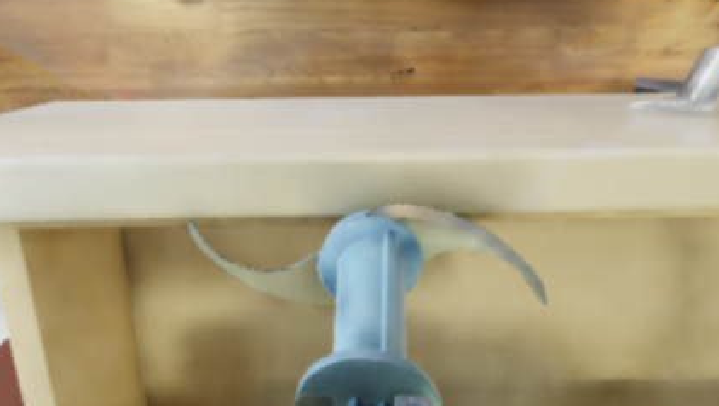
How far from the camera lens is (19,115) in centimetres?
20.2

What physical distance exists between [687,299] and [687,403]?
0.07 m

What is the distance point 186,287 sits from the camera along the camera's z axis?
0.25 metres

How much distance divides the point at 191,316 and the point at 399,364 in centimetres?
19.6

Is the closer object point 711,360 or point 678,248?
point 678,248

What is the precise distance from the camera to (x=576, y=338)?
10.55 inches

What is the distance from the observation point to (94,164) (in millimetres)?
130

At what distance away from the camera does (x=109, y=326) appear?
0.23m

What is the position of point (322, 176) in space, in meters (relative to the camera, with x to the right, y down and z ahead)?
(-0.011, -0.008, 0.134)

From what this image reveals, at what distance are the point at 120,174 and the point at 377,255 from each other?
0.07 meters

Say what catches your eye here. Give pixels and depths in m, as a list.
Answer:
- food processor blades [370, 287]: 0.112 m

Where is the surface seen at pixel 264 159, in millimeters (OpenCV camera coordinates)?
(-27, -13, 132)

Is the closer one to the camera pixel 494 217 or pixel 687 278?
pixel 494 217

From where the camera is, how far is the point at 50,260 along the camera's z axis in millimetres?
181

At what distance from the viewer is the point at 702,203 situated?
0.14 m

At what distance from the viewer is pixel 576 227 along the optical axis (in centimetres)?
24.6

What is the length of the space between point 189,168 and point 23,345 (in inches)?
4.28

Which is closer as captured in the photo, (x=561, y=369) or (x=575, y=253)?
(x=575, y=253)
